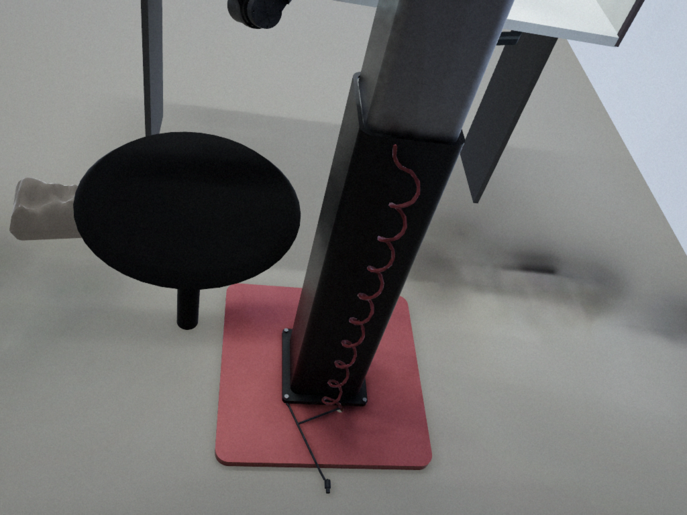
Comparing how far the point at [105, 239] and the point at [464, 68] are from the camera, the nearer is the point at [464, 68].
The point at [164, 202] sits 47 inches from the camera.
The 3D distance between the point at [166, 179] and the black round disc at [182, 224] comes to 5 inches.
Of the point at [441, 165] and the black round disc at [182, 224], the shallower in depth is the point at [441, 165].
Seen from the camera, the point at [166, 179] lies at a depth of 49 inches.
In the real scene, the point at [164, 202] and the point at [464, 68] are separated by 25 inches, point to point.
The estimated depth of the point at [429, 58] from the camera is 33 inches.
